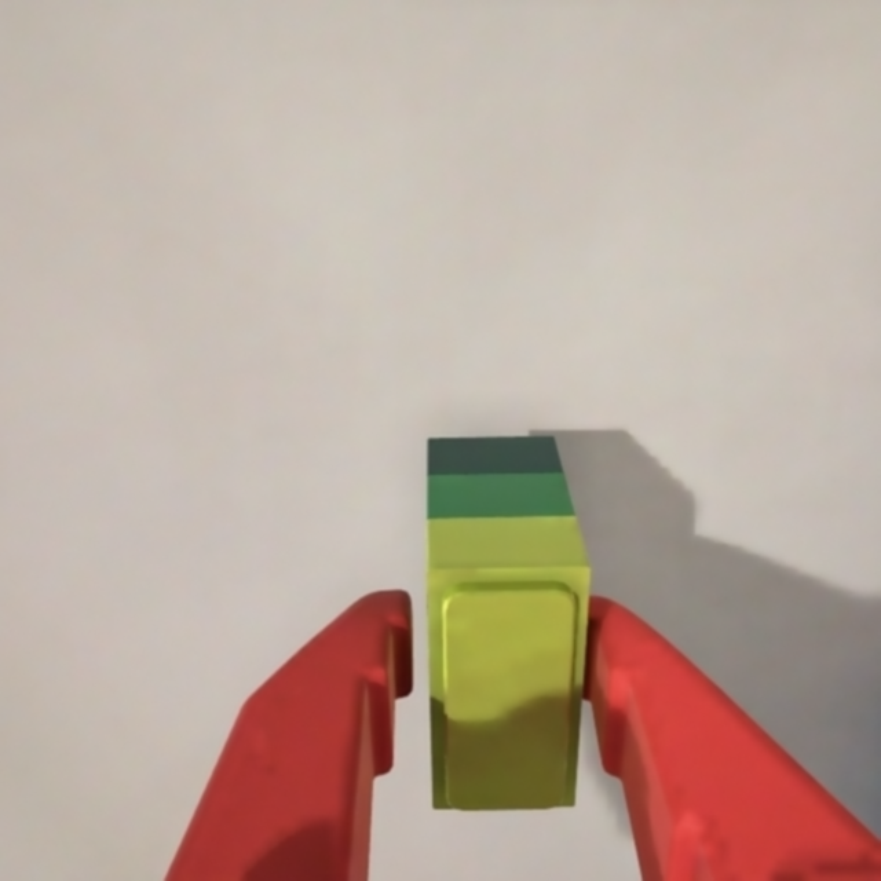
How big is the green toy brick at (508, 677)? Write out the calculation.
Physical span ≈ 4.2 cm
Endpoints: (508, 436), (508, 809)
Span in the image = 809 − 436 = 373 px
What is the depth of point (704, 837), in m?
0.071
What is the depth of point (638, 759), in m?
0.086
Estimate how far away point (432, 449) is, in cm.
11.2
